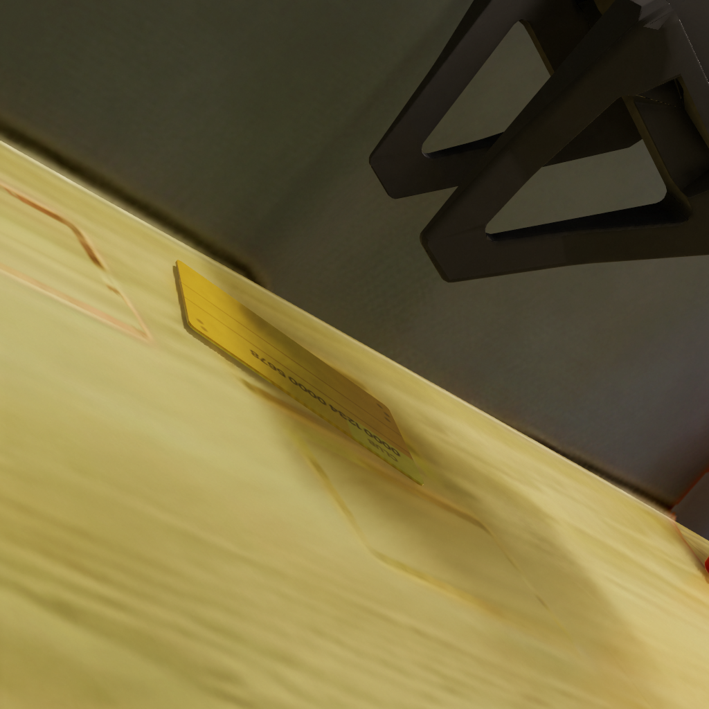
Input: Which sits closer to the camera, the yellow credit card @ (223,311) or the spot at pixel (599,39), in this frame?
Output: spot at pixel (599,39)
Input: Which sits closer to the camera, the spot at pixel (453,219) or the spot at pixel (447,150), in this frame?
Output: spot at pixel (453,219)
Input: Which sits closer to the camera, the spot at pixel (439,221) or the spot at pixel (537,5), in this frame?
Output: spot at pixel (439,221)
